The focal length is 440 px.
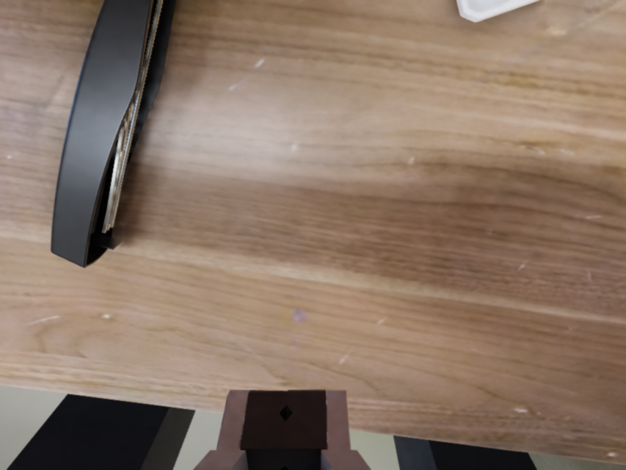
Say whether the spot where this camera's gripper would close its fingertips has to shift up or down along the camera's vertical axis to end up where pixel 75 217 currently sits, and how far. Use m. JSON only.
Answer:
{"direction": "up", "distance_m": 0.052}

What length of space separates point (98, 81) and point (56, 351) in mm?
182

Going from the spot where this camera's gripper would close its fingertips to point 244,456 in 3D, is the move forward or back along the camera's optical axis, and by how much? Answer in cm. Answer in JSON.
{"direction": "back", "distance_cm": 2.1}

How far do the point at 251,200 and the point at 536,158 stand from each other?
158mm

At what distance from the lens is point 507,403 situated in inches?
11.50

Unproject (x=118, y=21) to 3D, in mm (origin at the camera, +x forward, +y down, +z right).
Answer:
(190, -91, -83)

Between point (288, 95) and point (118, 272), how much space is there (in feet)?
0.475

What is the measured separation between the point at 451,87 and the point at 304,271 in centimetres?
12.9

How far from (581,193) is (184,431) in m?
0.694

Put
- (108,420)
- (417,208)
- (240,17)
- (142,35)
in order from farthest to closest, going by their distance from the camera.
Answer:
(108,420)
(417,208)
(240,17)
(142,35)

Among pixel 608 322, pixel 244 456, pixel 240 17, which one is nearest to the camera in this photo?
pixel 244 456

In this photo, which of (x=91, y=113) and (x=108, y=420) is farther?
(x=108, y=420)

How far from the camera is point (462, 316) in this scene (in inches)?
10.68

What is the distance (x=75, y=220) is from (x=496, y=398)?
274 millimetres

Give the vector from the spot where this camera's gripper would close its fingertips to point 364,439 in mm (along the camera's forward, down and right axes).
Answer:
(1287, 605, 169)

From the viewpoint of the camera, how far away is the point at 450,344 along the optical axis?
278 millimetres

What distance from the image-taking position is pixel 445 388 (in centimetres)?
28.9

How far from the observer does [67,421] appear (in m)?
0.565

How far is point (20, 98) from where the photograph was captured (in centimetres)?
23.4

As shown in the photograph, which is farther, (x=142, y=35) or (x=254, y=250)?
(x=254, y=250)

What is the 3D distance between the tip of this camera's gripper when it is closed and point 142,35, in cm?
16.4

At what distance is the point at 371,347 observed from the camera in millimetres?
280

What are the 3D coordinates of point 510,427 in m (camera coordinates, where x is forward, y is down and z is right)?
(0.299, 0.130, 0.134)

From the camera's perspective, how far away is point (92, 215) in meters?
0.219

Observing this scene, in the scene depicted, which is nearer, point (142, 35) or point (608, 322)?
point (142, 35)

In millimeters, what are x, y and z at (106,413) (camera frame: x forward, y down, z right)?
(585, 234, -272)

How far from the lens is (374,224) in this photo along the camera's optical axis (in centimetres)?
25.3
